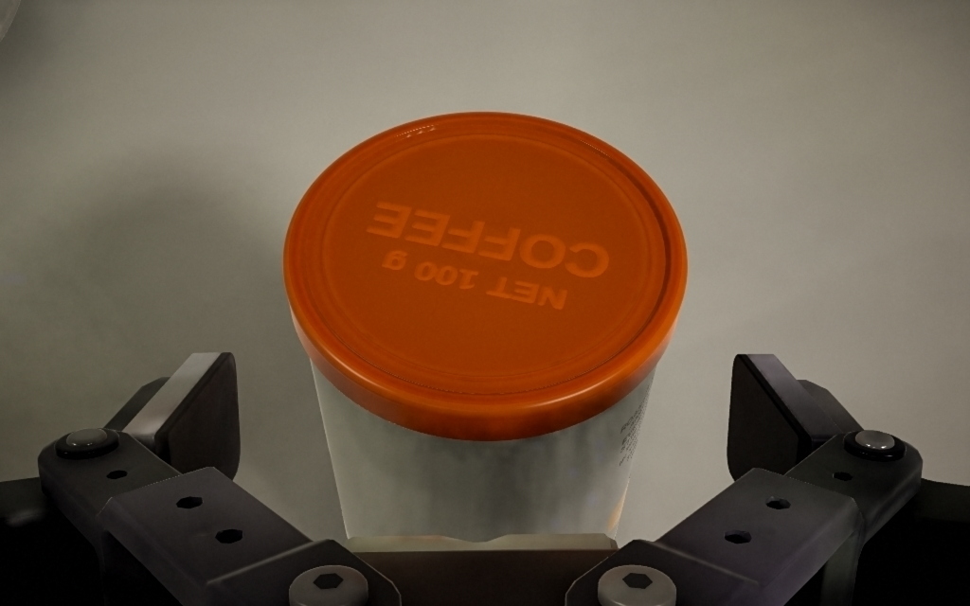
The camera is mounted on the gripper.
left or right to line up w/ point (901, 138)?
Right.

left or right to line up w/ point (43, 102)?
Left.

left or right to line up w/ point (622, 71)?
Right.

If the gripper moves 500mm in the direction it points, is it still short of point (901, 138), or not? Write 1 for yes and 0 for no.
0

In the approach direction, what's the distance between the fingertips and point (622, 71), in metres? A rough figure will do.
Point (622, 71) is 0.27m ahead.

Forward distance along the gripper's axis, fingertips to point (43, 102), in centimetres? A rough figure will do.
25cm in the pointing direction.

